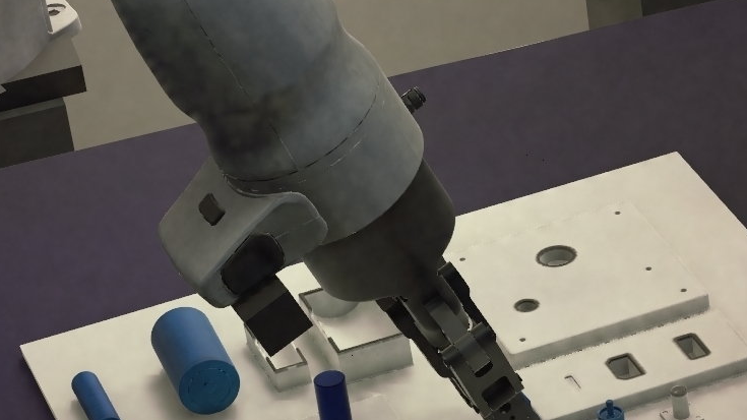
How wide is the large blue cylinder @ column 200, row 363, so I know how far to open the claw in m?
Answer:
0.03
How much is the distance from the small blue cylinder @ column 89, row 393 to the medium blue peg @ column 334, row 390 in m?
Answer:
0.15
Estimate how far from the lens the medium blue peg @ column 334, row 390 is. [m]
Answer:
1.89
